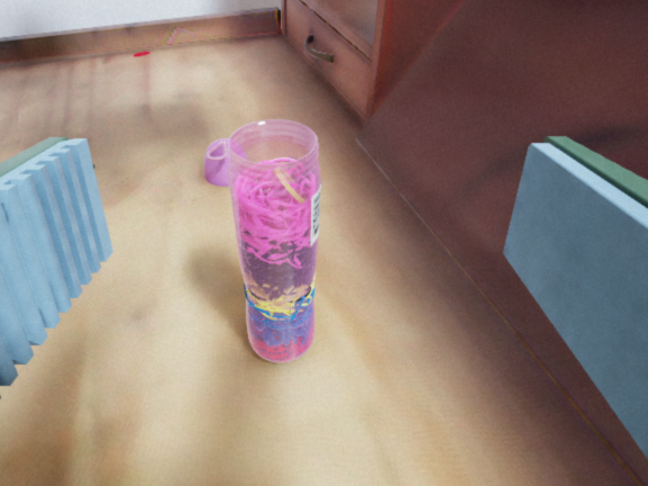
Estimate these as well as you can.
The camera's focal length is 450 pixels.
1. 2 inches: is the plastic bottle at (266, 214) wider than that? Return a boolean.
false
